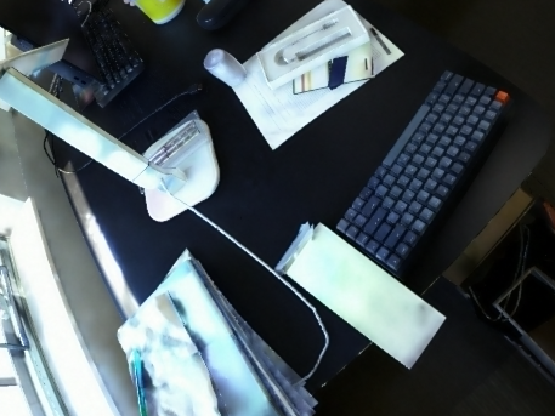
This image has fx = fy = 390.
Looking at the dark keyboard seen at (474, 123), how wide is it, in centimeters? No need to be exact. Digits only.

12

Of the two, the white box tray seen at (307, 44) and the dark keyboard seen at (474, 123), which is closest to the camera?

dark keyboard

